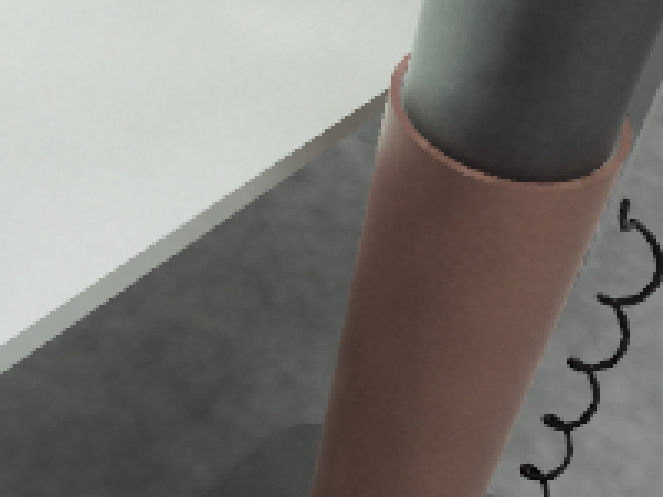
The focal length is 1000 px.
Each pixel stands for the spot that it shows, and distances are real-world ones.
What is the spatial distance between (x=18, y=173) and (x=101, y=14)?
0.20 m

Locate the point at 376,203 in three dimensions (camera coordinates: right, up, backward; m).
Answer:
(0.034, 0.034, -0.744)

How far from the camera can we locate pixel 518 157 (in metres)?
0.64

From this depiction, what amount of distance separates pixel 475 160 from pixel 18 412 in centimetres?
98.4

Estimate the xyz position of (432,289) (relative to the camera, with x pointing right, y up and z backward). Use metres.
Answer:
(0.074, -0.030, -0.729)

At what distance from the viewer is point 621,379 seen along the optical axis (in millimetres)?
1585

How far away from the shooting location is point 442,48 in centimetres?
61.9

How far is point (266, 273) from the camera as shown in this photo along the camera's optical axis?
1.66 m

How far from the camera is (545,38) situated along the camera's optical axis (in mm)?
569

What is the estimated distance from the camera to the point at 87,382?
4.858 ft

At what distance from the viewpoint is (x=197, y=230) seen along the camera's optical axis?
2.326 feet

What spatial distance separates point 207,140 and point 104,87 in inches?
3.77

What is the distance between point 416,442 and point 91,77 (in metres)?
0.40

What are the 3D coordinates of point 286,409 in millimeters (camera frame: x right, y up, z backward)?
(-62, -230, -1484)

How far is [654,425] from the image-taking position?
1.53 m

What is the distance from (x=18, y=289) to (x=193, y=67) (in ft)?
0.83

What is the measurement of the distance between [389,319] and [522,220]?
6.34 inches

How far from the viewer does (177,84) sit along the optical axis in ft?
2.59
